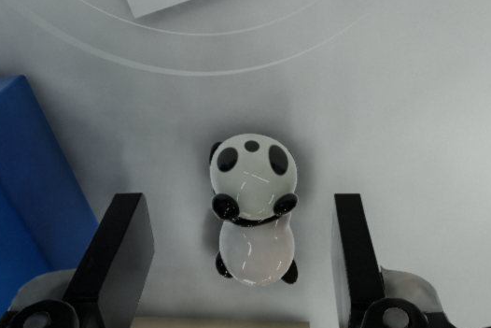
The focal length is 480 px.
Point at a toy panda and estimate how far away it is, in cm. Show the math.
Position in the image: (239, 168)
Endpoints: (212, 211), (293, 208)
Size in the image = sqrt((293 - 212)^2 + (211 - 208)^2) = 81 px
Actual size ≈ 2.1 cm
Distance from the camera = focal length * actual size / size in the image = 480 * 2.1 / 81 = 12.4 cm
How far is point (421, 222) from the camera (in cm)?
15.1
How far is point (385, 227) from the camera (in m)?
0.152
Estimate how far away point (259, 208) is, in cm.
11.9
